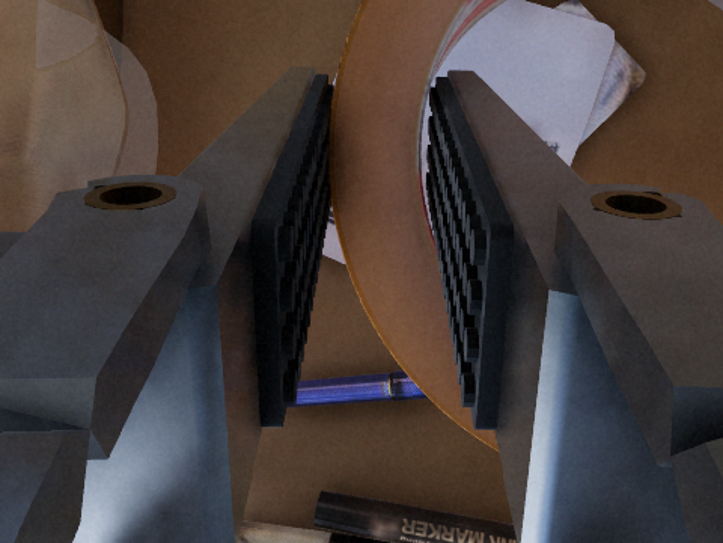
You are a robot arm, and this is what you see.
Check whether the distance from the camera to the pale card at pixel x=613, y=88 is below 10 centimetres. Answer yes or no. no
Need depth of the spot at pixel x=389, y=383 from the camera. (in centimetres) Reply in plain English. In camera coordinates, the spot at pixel x=389, y=383 has a depth of 32 centimetres.
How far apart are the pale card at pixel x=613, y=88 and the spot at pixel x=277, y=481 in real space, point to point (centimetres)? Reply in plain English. The actual distance between the pale card at pixel x=613, y=88 and the spot at pixel x=277, y=481 is close to 22 centimetres.
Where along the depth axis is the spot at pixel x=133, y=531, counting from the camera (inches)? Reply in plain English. Looking through the camera, the spot at pixel x=133, y=531 is about 2 inches away.
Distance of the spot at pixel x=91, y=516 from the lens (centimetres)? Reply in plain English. Looking through the camera, the spot at pixel x=91, y=516 is about 6 centimetres away.
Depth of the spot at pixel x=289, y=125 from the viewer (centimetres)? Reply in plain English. The camera is separated from the spot at pixel x=289, y=125 by 9 centimetres.
